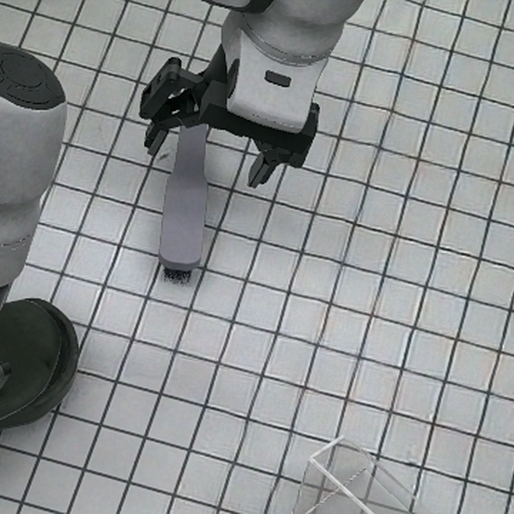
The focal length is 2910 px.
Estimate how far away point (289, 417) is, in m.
2.453
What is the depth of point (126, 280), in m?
2.522
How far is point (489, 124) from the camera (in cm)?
268.8
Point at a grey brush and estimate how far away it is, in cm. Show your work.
Pixel: (177, 242)
Endpoints: (164, 200), (206, 204)
Span in the image = sqrt((206 - 164)**2 + (204 - 200)**2) = 42 px
True span ~ 3.7 cm
Distance from the camera = focal length * true span / span in the image = 2910 * 3.7 / 42 = 256.4 cm
